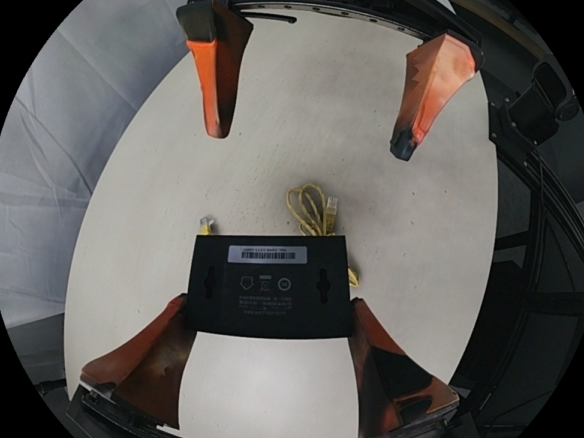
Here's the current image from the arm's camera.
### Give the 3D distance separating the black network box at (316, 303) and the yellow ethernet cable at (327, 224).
approximately 5.6 inches

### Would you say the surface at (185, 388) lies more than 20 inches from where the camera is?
nope

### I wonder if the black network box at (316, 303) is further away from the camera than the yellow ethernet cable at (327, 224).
nope

